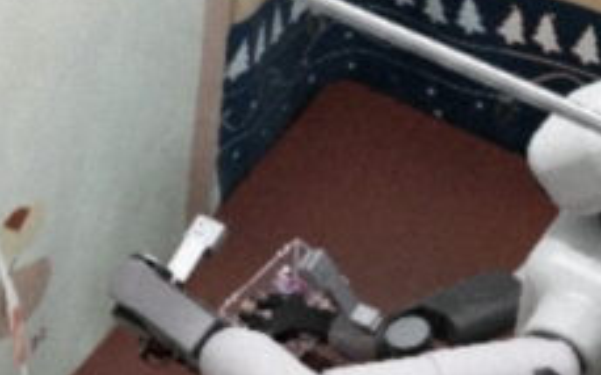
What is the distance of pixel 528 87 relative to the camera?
7.030ft

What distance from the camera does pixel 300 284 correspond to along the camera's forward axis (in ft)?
11.35

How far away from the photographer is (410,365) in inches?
110.19

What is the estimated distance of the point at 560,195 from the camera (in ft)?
9.38

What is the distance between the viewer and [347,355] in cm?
333.1

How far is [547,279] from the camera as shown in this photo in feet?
9.55

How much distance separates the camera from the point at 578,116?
2.12 metres

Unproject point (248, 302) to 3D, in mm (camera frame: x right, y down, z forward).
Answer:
(-73, 162, 3427)

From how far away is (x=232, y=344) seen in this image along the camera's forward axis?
2.84m

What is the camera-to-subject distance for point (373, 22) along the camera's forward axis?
2.19 meters
